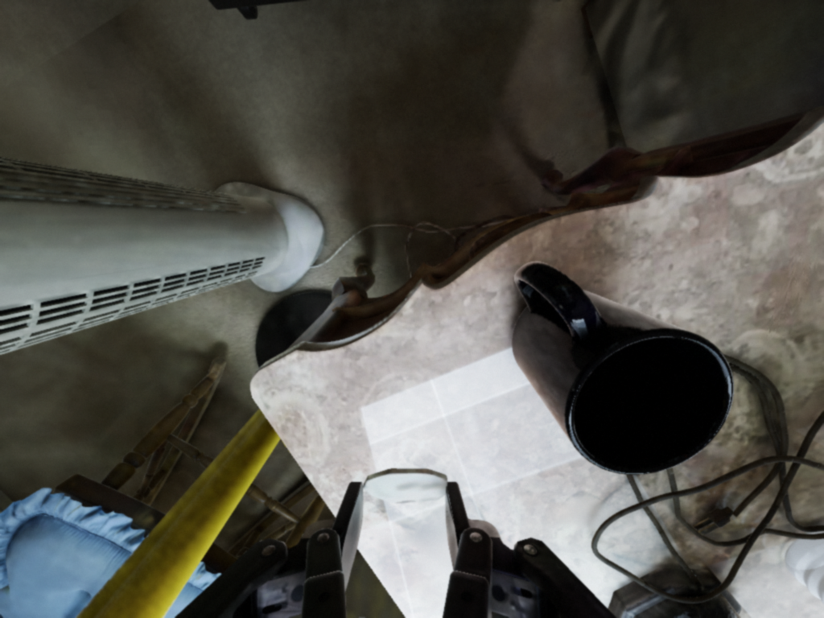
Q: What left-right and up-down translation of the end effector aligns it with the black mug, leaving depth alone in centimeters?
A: 15.1 cm to the right and 4.8 cm up in the gripper frame.
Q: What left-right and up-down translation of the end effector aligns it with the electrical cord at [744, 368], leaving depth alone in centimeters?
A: 27.2 cm to the right and 5.4 cm up in the gripper frame.
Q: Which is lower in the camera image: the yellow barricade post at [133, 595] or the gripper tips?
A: The yellow barricade post at [133, 595] is lower in the camera image.
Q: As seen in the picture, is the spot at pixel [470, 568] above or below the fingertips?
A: In the picture, the spot at pixel [470, 568] is below the fingertips.
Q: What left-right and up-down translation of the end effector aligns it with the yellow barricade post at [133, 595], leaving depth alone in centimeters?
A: 24.3 cm to the left and 15.1 cm down in the gripper frame.
